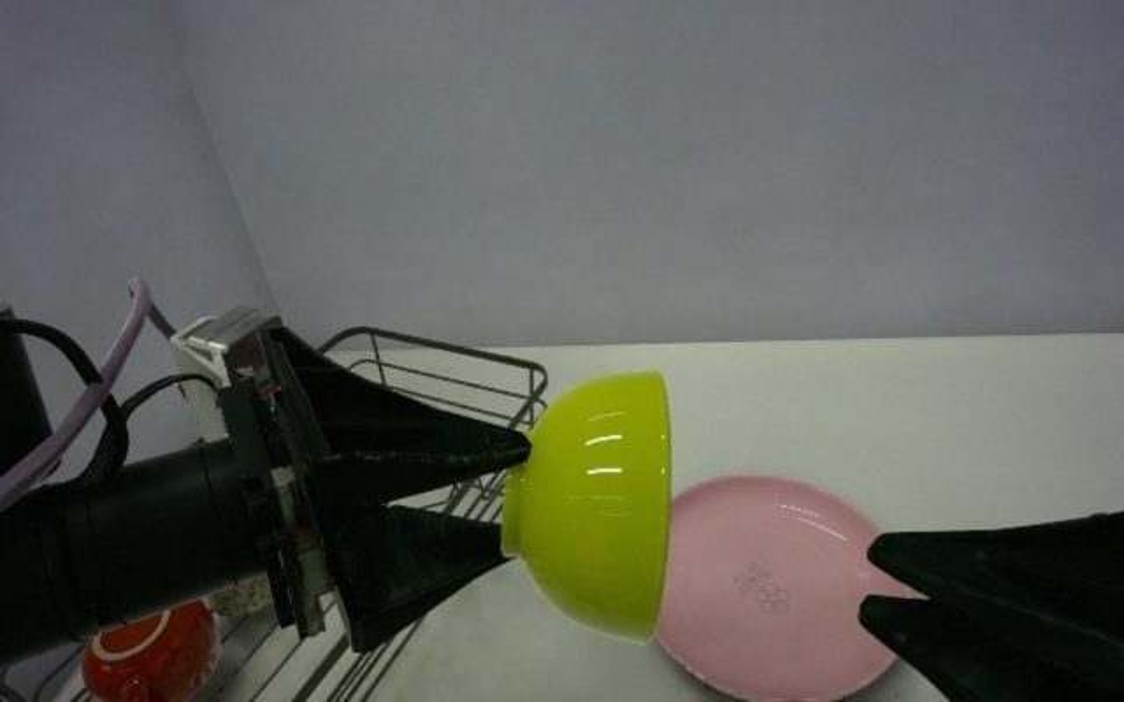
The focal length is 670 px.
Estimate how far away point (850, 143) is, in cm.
65.8
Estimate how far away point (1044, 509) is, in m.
0.552
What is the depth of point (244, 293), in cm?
81.3
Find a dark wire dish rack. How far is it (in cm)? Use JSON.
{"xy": [522, 364], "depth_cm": 61.8}
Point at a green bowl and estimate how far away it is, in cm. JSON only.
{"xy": [610, 506], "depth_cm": 23.2}
